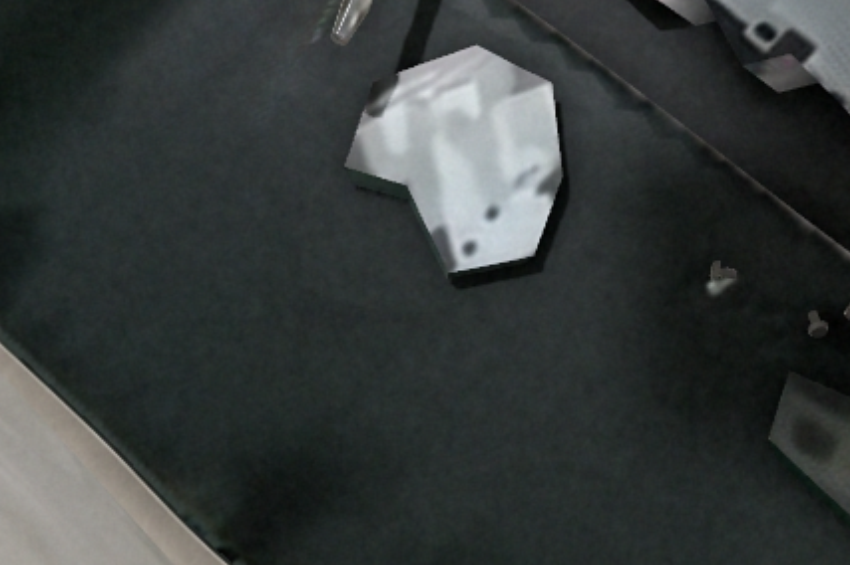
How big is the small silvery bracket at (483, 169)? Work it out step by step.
Actual span ≈ 6.3 cm
Edges: (358, 124), (555, 195)
Span in the image = √((555 - 358)² + (195 - 124)²) = 209 px
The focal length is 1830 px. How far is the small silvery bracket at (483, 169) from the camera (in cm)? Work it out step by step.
Depth = focal length × actual span / span in the image = 1830 × 6.3 / 209 = 55.2 cm
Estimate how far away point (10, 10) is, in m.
0.55
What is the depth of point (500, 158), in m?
0.52
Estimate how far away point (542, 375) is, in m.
0.51
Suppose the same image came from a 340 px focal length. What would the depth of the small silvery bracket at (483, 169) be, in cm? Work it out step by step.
Depth = focal length × actual span / span in the image = 340 × 6.3 / 209 = 10.2 cm
